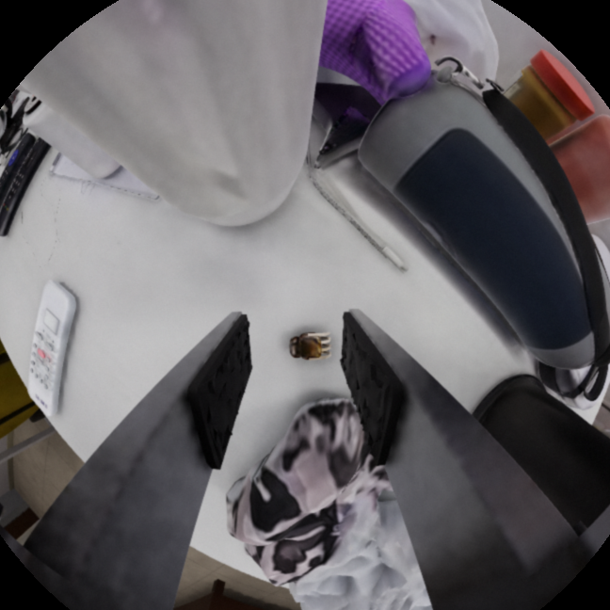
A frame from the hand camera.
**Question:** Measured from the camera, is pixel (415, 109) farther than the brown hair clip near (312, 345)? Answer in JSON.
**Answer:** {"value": false}

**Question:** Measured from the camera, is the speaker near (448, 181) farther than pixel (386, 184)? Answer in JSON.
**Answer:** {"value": false}

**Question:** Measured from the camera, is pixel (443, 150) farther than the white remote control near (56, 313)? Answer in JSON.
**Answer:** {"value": false}

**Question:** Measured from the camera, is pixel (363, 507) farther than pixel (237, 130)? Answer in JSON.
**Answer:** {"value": true}

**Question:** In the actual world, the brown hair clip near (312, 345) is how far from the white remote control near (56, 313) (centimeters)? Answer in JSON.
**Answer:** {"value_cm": 22.6}

